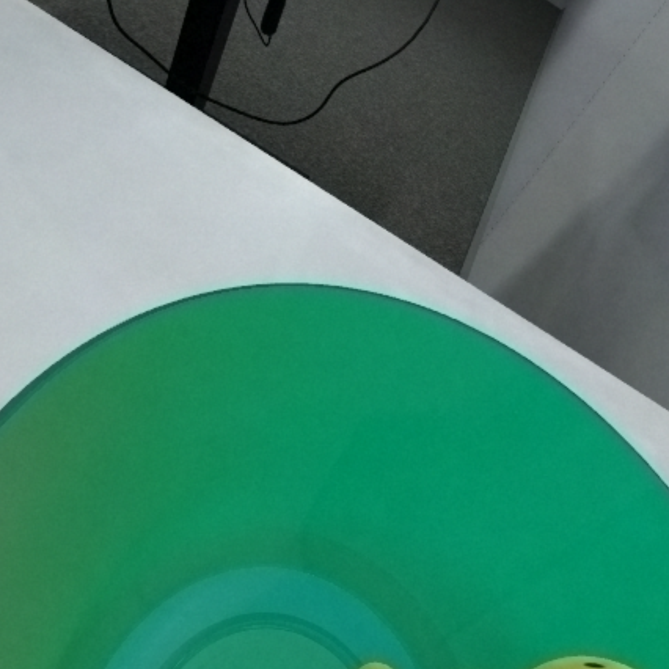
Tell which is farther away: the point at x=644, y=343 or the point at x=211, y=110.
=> point at x=211, y=110
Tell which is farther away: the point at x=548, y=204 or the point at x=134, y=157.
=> point at x=548, y=204
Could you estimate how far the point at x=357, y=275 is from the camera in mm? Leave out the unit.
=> 288
